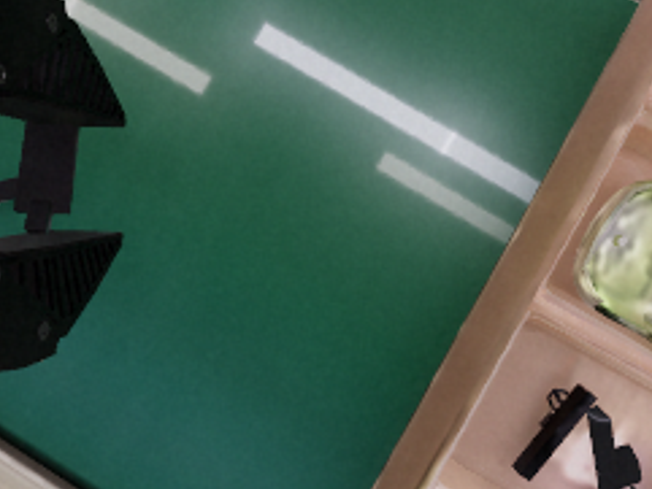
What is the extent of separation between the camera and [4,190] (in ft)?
0.84

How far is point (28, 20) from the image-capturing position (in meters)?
0.14

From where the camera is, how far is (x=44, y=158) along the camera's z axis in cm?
19.2

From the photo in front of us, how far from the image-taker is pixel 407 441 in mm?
240

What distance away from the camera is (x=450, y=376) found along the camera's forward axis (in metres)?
0.23
